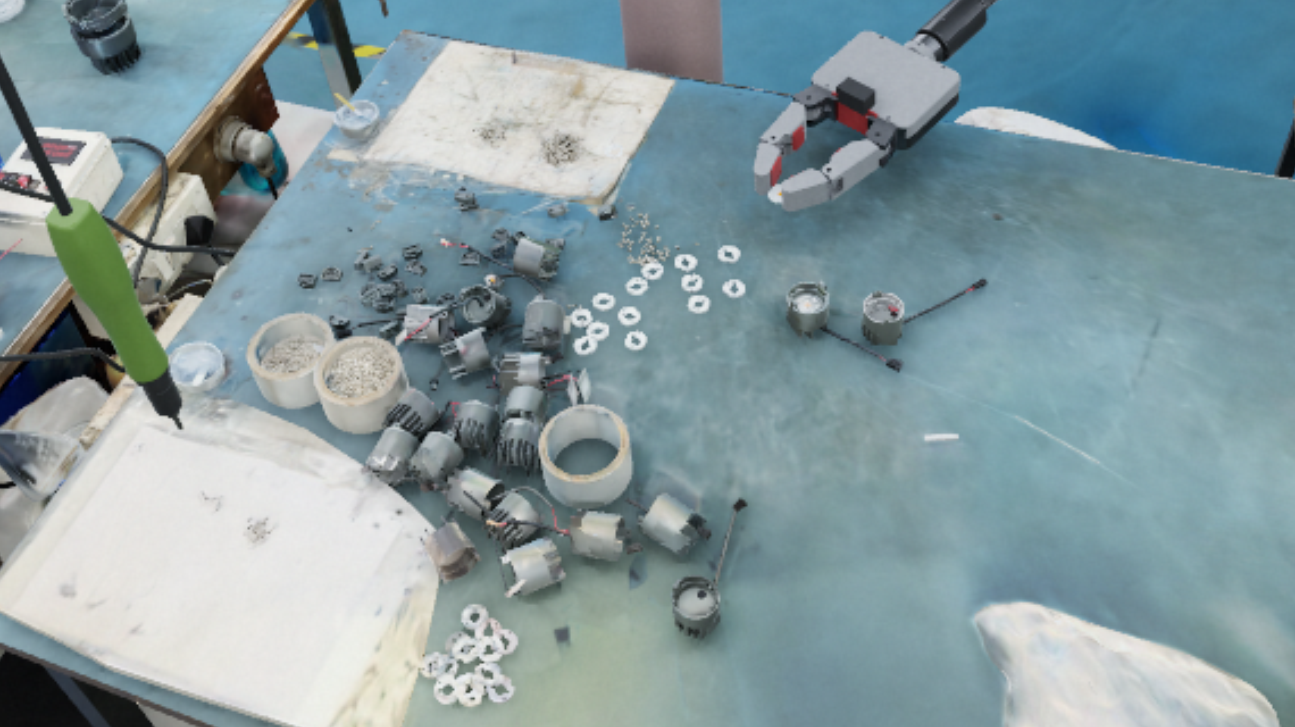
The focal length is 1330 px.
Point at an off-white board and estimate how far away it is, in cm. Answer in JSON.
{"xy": [439, 144], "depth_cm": 176.0}
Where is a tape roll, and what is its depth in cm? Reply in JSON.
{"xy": [337, 410], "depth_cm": 142.6}
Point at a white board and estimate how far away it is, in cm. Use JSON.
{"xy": [323, 609], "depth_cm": 129.0}
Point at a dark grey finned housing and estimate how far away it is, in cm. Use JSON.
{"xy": [105, 5], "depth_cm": 197.9}
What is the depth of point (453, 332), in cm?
152.4
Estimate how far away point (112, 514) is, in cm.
139.8
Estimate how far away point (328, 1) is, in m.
2.19
